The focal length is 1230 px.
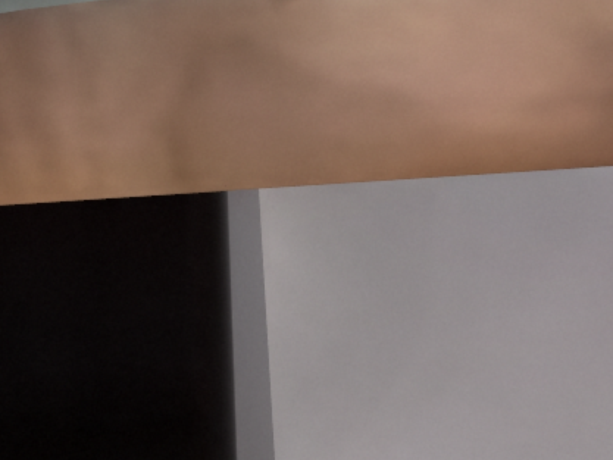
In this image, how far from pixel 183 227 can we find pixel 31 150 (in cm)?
16.4

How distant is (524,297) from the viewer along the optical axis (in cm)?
128.6

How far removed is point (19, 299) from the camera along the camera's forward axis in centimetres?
54.8

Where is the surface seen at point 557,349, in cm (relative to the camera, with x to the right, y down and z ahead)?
(27.4, 13.0, 135.3)

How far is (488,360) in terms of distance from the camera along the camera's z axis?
1360mm

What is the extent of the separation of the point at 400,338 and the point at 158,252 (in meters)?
0.791

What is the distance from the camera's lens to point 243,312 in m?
0.591

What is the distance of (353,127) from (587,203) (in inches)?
32.38

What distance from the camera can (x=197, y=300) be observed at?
1.753 ft

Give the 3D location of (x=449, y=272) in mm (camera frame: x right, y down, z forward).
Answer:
(144, 43, 1250)

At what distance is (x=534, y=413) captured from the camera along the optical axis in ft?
4.719

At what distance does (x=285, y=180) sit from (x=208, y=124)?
0.037 metres

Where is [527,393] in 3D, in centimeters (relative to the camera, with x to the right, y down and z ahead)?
(25.1, 18.6, 140.8)

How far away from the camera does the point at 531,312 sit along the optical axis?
4.280ft

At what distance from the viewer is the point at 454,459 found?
149.7 centimetres

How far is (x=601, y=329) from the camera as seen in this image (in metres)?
1.334
